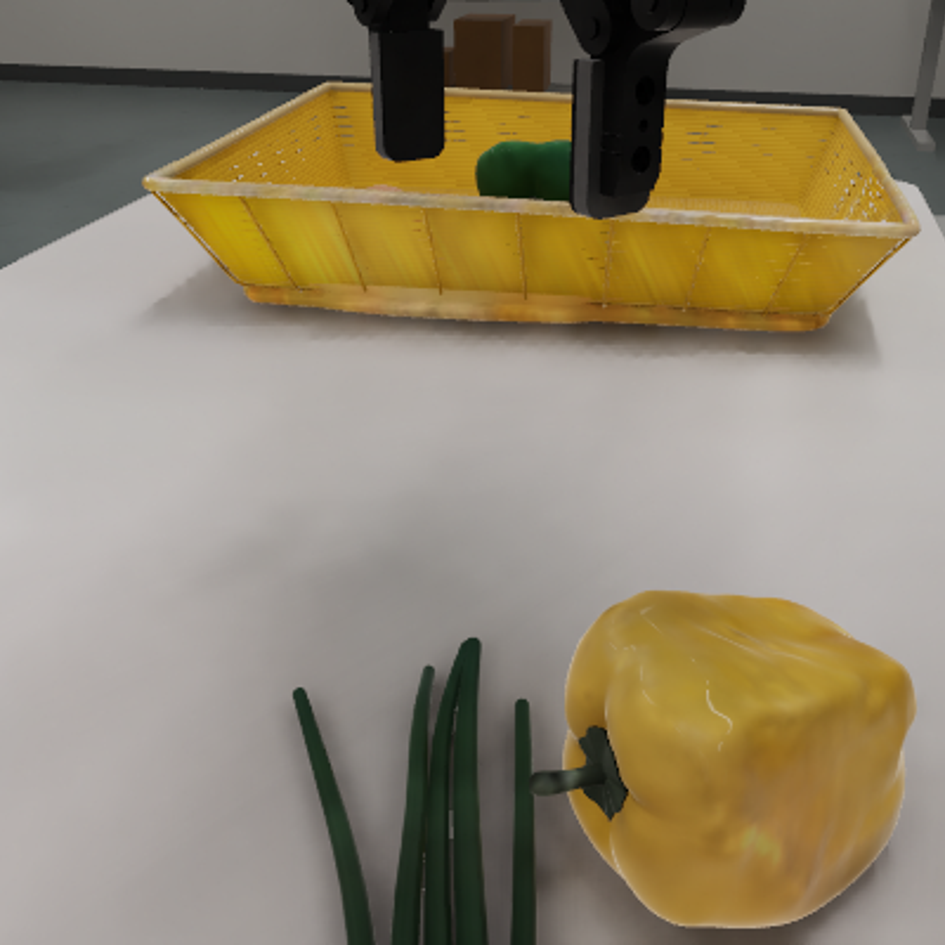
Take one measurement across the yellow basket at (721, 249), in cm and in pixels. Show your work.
Real size ≈ 38.9 cm
Edges: (144, 187), (921, 227)
Size in the image = √((921 - 144)² + (227 - 187)²) = 778 px
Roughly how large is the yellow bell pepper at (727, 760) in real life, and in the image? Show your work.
Real size ≈ 8.8 cm
Edges: (565, 703), (897, 820)
Size in the image = √((897 - 565)² + (820 - 703)²) = 352 px
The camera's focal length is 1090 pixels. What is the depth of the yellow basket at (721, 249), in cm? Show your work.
Distance = focal length · real size / size in the image = 1090 · 38.9 / 778 = 54.5 cm
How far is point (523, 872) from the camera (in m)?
0.258
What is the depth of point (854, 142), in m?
0.732
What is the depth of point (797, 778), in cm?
23.3
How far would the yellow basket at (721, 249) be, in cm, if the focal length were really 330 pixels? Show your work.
Distance = focal length · real size / size in the image = 330 · 38.9 / 778 = 16.5 cm
